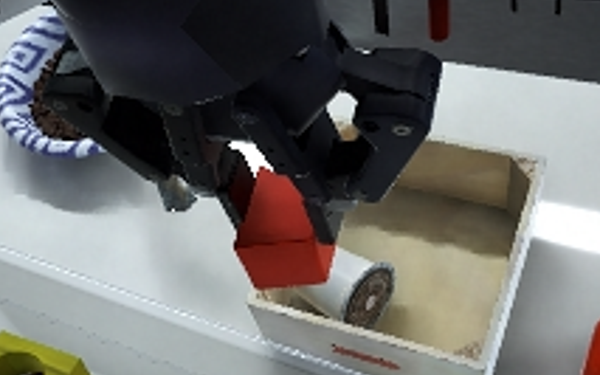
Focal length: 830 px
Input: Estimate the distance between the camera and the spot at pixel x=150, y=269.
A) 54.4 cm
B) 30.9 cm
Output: A)
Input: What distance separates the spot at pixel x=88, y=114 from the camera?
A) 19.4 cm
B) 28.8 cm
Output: B)
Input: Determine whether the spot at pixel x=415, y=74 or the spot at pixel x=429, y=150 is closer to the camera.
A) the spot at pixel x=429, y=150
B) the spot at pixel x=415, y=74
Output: B)
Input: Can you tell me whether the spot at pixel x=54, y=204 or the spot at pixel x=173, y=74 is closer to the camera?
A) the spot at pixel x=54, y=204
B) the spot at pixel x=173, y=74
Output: B)
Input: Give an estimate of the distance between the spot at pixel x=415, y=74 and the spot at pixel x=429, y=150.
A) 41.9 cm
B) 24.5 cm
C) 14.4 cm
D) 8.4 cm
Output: B)
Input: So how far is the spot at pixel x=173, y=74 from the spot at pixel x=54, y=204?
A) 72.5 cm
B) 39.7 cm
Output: B)
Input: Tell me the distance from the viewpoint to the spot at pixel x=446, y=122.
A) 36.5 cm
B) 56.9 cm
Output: B)
